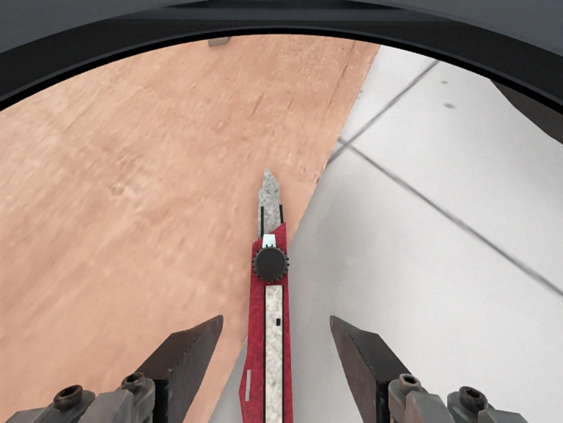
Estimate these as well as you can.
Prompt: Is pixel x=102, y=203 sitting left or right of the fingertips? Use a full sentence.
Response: To center on pixel x=102, y=203, the arm must translate left.

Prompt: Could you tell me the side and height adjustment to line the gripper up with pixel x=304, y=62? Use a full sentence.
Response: To aim the arm at pixel x=304, y=62, jog it 30 mm right and 244 mm up.

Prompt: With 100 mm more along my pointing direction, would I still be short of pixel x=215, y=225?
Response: no

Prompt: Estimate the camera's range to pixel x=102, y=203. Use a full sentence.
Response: As far as I can tell, pixel x=102, y=203 is 189 mm from the camera.

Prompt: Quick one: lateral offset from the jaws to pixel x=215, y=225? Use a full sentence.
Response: To line the gripper up with pixel x=215, y=225, it needs to move 51 mm left.

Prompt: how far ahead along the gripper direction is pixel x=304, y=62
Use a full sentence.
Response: In the pointing direction, the distance still to close between the jaws and pixel x=304, y=62 is 132 mm.

